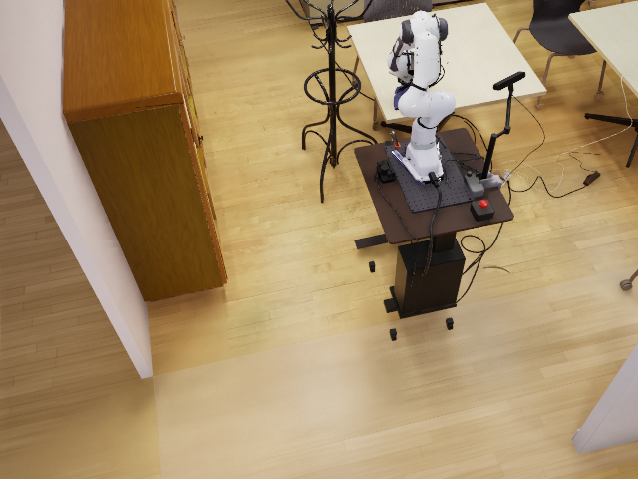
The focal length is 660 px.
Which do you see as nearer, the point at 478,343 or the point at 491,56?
the point at 478,343

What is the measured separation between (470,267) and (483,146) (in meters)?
1.019

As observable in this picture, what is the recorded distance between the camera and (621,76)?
3.671m

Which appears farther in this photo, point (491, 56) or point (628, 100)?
point (628, 100)

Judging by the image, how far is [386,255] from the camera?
3827 millimetres

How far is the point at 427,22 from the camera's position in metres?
2.890

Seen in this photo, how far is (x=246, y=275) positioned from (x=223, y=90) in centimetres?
169.3

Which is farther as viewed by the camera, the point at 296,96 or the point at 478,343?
the point at 296,96

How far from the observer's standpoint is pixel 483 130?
4444mm

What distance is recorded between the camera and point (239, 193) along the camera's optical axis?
4183 mm

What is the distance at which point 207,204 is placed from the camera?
308.3 cm

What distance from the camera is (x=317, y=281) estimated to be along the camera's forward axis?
3.734m

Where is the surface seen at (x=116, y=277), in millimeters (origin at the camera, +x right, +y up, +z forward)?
(-920, -174, 2974)

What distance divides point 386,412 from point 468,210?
107.0cm

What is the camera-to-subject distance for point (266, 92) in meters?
4.787

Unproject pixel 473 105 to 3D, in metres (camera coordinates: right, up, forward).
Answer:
(0.836, 0.728, 3.562)

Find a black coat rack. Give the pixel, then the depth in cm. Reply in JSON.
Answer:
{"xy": [329, 31], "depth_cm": 345.9}

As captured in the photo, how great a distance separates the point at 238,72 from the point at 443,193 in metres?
2.430
